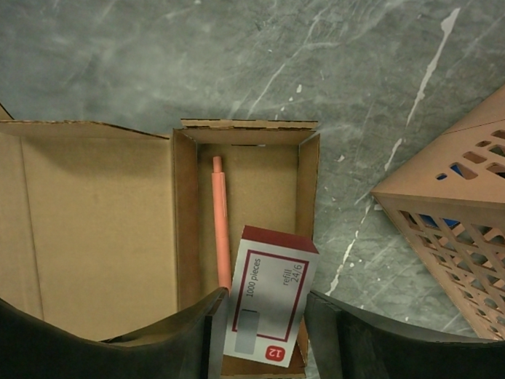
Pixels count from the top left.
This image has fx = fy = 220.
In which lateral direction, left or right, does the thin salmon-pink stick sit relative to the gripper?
Left

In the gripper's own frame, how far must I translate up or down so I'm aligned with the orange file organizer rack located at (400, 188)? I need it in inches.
0.7 inches up

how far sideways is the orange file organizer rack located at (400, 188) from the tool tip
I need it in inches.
4.2 inches right

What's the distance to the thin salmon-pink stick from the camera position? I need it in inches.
7.3 inches

